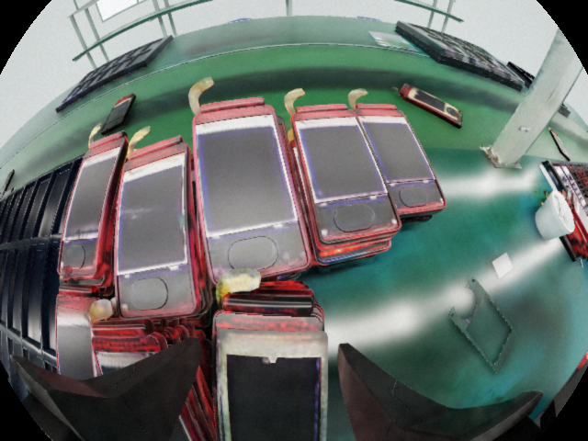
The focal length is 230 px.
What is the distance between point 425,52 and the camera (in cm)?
42.8

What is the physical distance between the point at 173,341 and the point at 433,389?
19.3 cm

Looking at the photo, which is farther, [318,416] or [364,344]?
[364,344]

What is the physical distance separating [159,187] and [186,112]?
0.24 meters

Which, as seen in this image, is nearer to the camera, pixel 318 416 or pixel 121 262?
pixel 318 416

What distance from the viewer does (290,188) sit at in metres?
0.12

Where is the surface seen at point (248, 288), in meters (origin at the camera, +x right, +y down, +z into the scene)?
(-0.020, 0.030, 0.096)

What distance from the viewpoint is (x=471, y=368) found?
0.12 meters

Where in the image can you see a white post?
(511, 153)

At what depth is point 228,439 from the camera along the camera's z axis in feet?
0.23

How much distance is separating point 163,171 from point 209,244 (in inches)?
2.28

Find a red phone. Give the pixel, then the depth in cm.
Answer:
(409, 96), 28.3 cm

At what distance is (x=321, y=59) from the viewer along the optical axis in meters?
0.36

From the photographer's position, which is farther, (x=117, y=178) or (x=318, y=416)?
(x=117, y=178)

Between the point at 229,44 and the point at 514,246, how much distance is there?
0.68 m

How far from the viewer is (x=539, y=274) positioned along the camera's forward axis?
0.15m

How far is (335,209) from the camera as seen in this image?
13.3cm

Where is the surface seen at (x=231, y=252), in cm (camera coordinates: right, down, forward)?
(-3.1, 1.6, 11.0)

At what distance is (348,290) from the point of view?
16.7 cm
